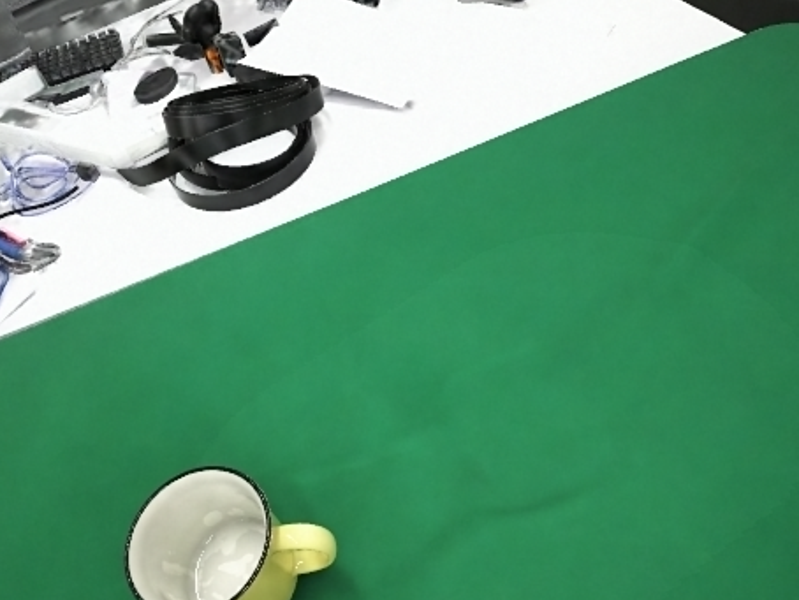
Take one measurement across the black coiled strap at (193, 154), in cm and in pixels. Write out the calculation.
Actual size ≈ 28.1 cm
Edge pixels: (116, 170), (313, 130)
Apparent size = √((313 - 116)² + (170 - 130)²) = 201 px
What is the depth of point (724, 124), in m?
0.57
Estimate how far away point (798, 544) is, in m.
0.35
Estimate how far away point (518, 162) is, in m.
0.61
